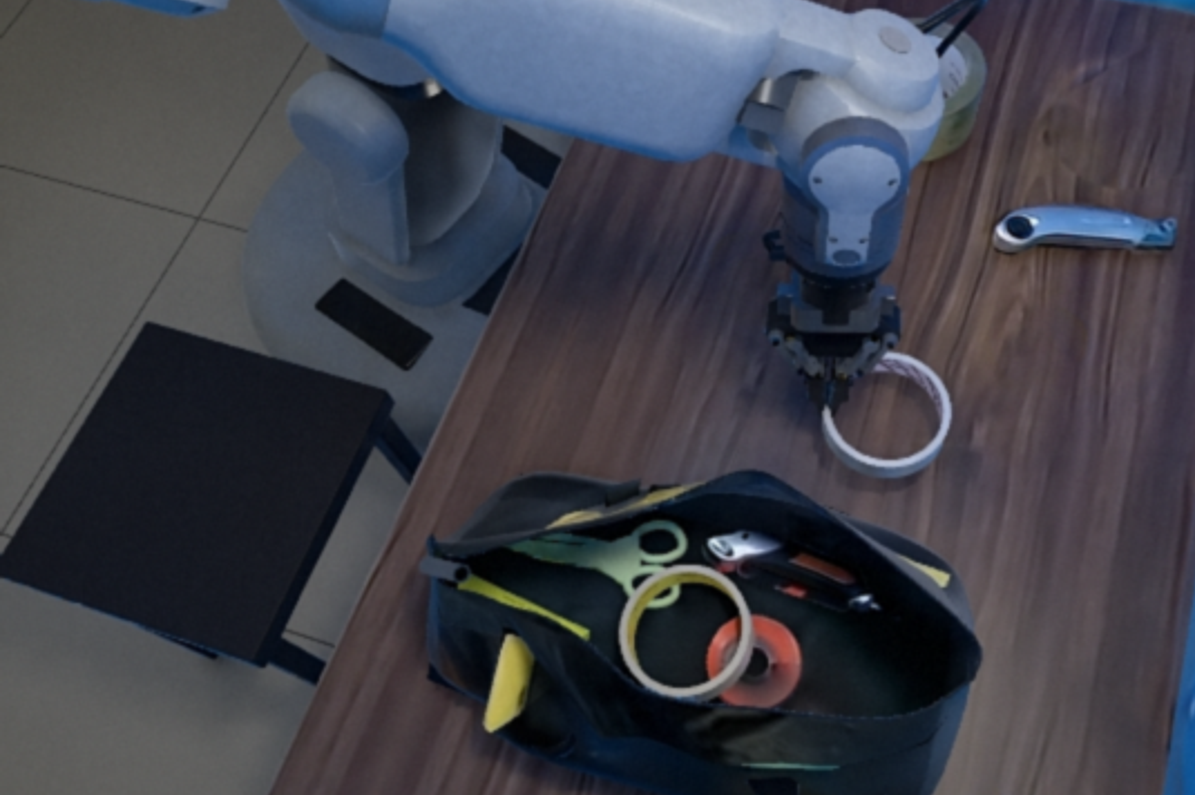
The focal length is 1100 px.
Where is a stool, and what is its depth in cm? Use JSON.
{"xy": [215, 445], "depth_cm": 122.0}
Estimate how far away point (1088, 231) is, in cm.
94.2
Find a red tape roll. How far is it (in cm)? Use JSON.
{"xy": [785, 679], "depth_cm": 78.2}
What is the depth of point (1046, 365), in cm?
90.4
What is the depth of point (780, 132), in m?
0.589
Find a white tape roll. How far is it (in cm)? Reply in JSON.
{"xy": [903, 470], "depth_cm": 81.4}
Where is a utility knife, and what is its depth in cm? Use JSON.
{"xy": [1095, 228], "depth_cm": 94.3}
